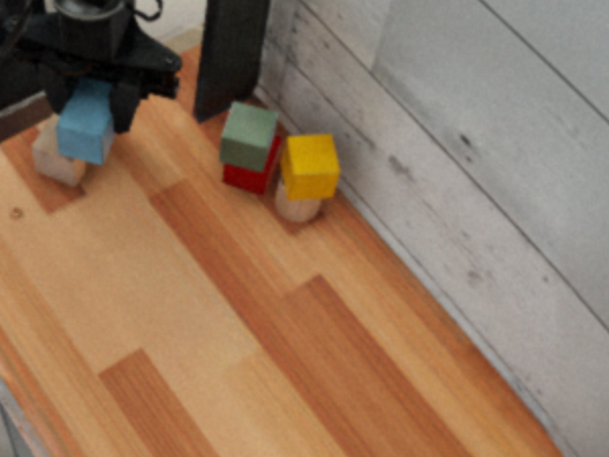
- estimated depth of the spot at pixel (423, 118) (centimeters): 57.4
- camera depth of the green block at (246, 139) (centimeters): 63.5
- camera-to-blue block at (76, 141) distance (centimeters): 60.5
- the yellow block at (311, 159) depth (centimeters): 63.3
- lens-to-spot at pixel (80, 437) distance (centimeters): 59.0
